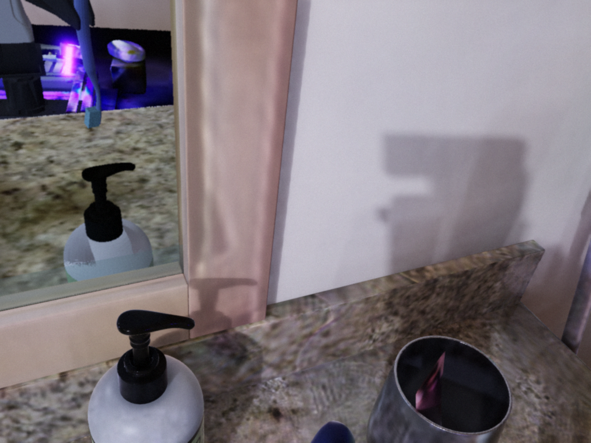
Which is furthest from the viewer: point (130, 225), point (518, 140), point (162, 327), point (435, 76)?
point (518, 140)

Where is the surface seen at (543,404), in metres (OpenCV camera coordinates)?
(0.225, 0.166, 0.480)

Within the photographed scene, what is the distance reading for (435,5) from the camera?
1.088 ft

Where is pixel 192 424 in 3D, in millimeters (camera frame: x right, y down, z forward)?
(-60, 118, 307)

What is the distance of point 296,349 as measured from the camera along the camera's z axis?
0.459m

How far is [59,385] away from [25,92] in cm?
20.9

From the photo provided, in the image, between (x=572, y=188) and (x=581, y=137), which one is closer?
(x=581, y=137)

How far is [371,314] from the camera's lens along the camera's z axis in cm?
47.5

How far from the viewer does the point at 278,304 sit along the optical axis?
0.437 metres

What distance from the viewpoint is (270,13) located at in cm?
27.0

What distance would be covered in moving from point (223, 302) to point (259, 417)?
4.71 inches

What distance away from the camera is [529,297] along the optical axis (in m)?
0.627

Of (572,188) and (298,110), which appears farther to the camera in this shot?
(572,188)

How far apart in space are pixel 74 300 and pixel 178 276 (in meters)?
0.067

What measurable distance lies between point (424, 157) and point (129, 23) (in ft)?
0.788

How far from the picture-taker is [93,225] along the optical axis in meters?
0.317

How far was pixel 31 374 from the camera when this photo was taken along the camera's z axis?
348 mm

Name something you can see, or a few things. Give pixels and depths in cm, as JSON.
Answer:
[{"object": "small toothpaste tube", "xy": [432, 382], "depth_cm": 33.4}, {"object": "pump bottle", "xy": [145, 408], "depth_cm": 29.3}]
